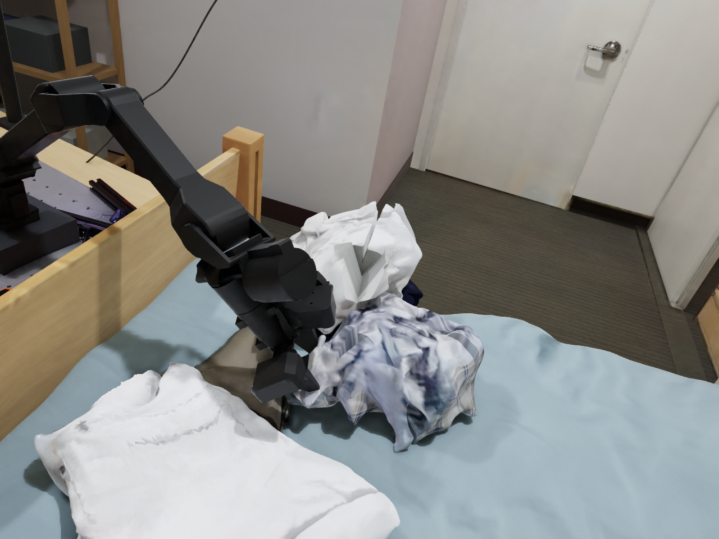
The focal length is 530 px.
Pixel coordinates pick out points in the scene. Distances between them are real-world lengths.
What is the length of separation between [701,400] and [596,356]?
17.7 centimetres

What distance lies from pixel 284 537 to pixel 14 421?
38.9 centimetres

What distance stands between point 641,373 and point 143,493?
816mm

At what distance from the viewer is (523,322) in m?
0.982

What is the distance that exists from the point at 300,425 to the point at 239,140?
55.0 centimetres

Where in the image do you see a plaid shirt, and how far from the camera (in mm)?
[380,344], 733 mm

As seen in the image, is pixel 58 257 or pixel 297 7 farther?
pixel 297 7

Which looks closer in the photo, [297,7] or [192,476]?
[192,476]

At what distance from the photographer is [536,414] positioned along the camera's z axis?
80.9 cm

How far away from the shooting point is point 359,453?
71.6 centimetres

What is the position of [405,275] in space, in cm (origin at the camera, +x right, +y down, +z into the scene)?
(7.5, 0.9, 85.4)

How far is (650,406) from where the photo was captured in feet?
2.877

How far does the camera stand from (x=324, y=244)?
0.847 m

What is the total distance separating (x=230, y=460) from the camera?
2.041ft

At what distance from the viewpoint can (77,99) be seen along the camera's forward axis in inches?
23.89

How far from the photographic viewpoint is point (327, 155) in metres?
2.446

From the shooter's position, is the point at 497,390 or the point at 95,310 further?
the point at 497,390

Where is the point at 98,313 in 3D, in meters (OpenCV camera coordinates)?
(-0.373, 0.063, 0.758)
